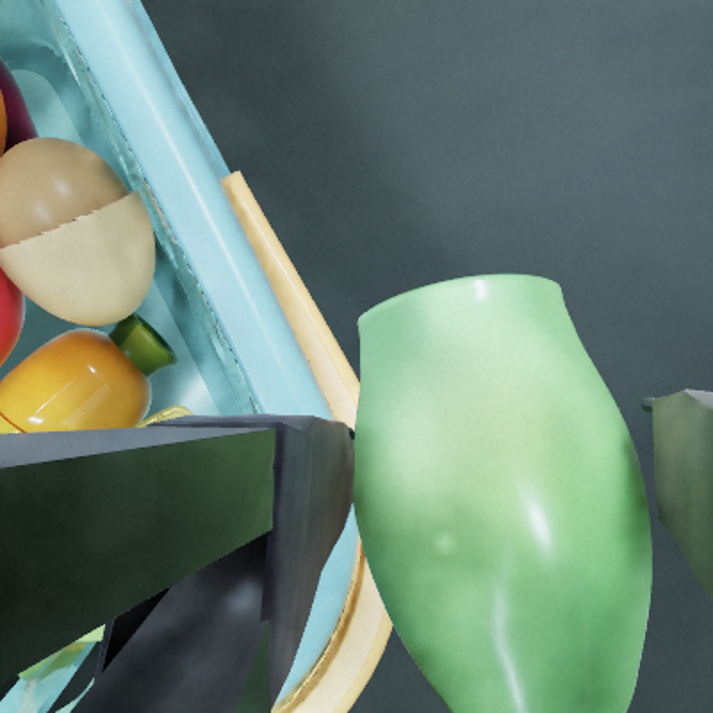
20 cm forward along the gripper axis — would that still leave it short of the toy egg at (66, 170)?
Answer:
No.
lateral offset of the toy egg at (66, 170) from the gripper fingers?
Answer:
11.0 cm left.
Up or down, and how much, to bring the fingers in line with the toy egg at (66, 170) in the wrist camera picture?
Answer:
0.4 cm up.
